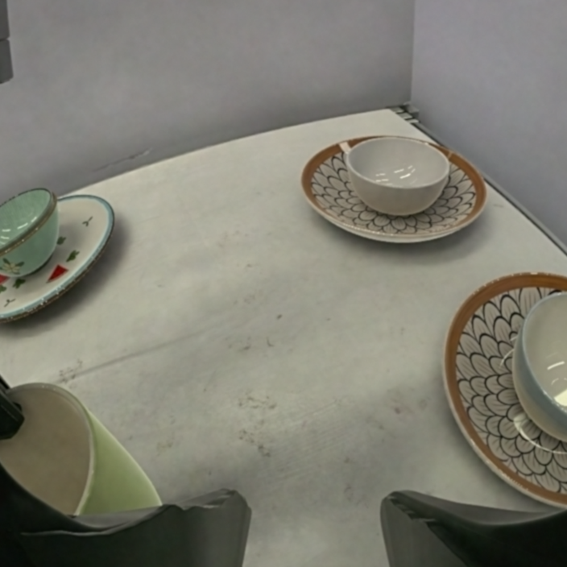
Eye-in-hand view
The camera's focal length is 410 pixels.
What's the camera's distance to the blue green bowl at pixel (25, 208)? 0.436 m
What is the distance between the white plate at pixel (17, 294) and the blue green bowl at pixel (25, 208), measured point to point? 0.113 m
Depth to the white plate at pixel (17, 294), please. 0.396 m
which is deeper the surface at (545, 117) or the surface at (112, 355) The surface at (545, 117)
